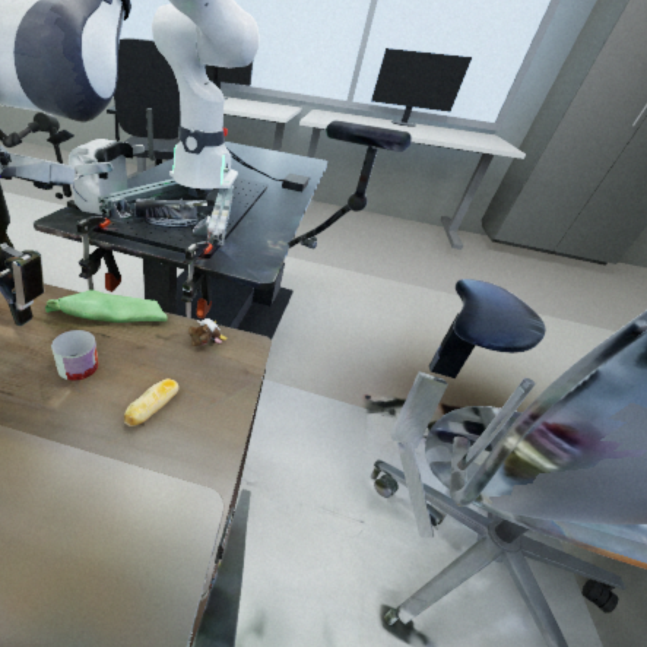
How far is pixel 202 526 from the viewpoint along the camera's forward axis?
0.986ft

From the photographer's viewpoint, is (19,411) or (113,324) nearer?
(19,411)

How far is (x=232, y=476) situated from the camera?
47.6 centimetres

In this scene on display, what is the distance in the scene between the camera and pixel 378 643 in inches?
39.30

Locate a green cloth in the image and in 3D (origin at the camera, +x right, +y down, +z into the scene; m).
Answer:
[145,308], at (-0.370, -0.027, 0.657)

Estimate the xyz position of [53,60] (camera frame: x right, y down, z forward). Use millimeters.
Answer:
(-238, -227, 260)

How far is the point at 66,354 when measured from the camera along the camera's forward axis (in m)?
0.526

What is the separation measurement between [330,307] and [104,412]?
1.773 m

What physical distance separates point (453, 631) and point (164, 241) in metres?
1.241

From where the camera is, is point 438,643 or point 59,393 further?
point 438,643

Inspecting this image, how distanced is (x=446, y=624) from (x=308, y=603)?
1.198 feet

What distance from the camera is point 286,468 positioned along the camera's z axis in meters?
1.295

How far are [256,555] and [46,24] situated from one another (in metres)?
1.214

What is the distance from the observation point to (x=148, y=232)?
2.581 feet

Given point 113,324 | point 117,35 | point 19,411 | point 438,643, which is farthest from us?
point 438,643

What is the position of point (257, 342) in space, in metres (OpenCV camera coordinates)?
(-0.150, 0.038, 0.704)

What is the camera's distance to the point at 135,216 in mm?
837

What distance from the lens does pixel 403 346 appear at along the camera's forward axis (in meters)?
2.077
